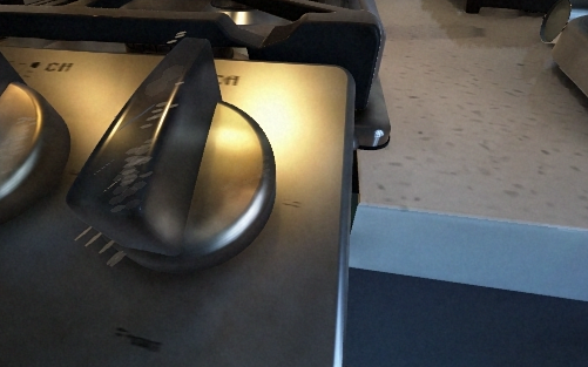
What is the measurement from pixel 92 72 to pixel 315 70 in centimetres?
8.7

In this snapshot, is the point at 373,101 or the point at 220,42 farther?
the point at 373,101

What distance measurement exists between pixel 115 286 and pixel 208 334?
1.09 inches

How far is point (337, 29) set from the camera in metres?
0.131

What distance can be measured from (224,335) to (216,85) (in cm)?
6.6

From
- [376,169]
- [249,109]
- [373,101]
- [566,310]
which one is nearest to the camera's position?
[249,109]

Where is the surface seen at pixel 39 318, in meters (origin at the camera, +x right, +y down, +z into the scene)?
(-0.064, 0.034, 0.074)

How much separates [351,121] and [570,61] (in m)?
0.176

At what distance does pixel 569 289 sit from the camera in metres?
0.133

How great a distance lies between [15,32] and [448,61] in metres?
0.257

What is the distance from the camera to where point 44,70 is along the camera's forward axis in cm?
12.1

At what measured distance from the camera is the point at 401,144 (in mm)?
150

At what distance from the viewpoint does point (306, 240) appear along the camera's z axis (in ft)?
0.286

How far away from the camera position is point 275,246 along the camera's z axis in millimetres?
86

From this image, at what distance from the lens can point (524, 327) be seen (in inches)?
7.89

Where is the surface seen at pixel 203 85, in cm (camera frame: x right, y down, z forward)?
(-2.3, -2.4, 7.9)

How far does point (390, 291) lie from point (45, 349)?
17.0 cm

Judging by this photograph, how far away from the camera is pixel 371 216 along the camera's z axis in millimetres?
120

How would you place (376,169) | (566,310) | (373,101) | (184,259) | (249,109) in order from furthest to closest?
(566,310), (373,101), (376,169), (249,109), (184,259)

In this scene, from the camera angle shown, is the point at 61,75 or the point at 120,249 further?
the point at 61,75

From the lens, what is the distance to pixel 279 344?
7.4 cm

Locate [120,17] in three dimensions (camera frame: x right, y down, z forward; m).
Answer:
(-0.075, -0.071, 0.134)

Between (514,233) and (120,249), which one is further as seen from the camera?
(514,233)
